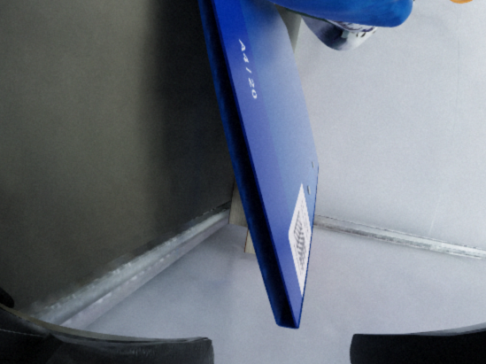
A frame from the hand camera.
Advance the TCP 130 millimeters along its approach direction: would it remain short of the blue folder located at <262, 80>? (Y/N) N.
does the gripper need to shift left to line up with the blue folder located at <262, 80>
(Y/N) Y.
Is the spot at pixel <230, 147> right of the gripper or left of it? Left.
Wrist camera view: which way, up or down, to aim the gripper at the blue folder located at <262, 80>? Up.
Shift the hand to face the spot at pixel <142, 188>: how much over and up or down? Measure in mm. Left: 65 millimeters, up: 48 millimeters.
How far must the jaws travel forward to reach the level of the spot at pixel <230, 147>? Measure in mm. Around 17 millimeters.
